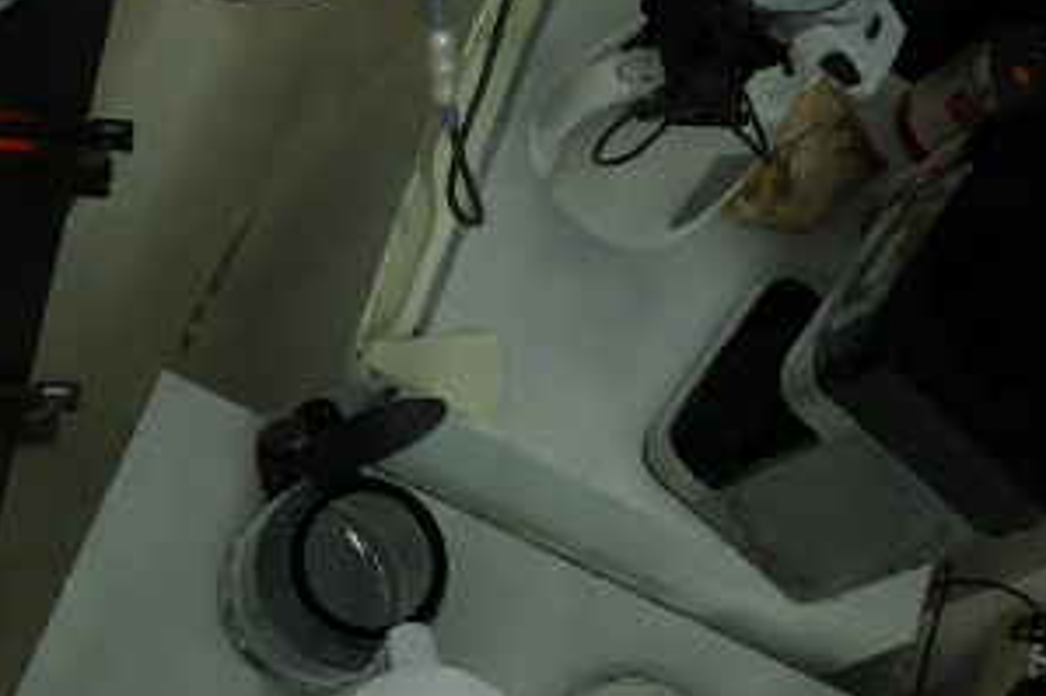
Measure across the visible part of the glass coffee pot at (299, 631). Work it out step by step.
Actual size ≈ 21.4 cm
Edge pixels: (332, 399), (332, 688)
Size in the image = 688 − 399 = 289 px
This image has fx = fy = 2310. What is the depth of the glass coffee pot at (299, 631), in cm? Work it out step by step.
Distance from the camera = focal length × actual size ÷ size in the image = 2310 × 21.4 ÷ 289 = 171.1 cm
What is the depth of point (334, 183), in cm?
218.6
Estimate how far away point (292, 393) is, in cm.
191.1
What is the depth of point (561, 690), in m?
1.868
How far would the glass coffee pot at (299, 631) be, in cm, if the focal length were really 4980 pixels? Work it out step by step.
Distance from the camera = focal length × actual size ÷ size in the image = 4980 × 21.4 ÷ 289 = 368.8 cm
